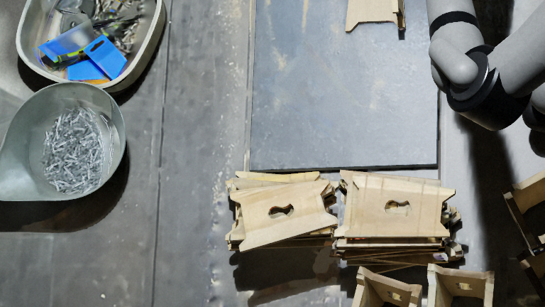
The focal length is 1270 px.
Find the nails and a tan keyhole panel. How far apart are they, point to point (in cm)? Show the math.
Nails: pixel (78, 157), depth: about 220.1 cm
Tan keyhole panel: pixel (434, 196), depth: about 190.2 cm
Gap across the image: about 58.2 cm
Depth gap = 220.1 - 190.2 = 29.9 cm
Distance = sqrt(gap across the image^2 + depth gap^2) = sqrt(58.2^2 + 29.9^2) = 65.4 cm
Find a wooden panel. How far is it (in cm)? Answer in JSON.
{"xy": [409, 253], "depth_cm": 195.3}
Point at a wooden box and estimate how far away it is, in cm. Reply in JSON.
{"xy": [516, 197], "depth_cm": 191.9}
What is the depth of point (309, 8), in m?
2.181
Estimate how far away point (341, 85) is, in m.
2.133
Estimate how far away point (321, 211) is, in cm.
194.4
